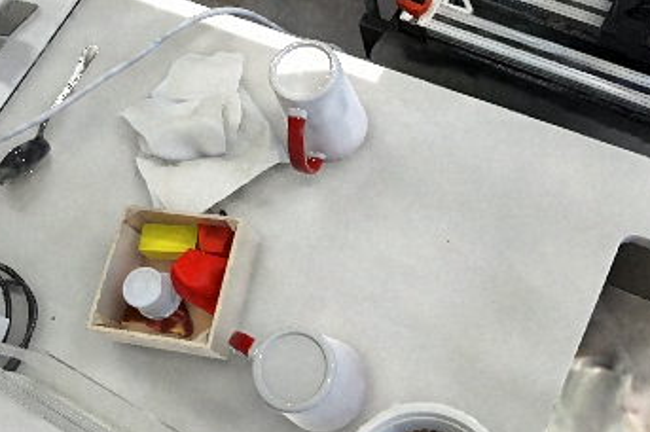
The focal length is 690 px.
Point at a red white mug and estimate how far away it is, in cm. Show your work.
Position in the image: (323, 139)
Edges: (302, 40), (333, 160)
Apparent size = √((333 - 302)² + (160 - 40)²) = 124 px
True size ≈ 13.4 cm
Distance = focal length · true size / apparent size = 690 · 13.4 / 124 = 74.6 cm
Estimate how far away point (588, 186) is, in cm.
69.6
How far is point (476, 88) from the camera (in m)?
0.791
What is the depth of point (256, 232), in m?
0.740
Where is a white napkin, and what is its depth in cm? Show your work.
Position in the image: (215, 139)
Edges: (136, 160), (255, 106)
Apparent size = √((255 - 136)² + (160 - 106)²) = 131 px
True size ≈ 15.1 cm
Distance = focal length · true size / apparent size = 690 · 15.1 / 131 = 79.5 cm
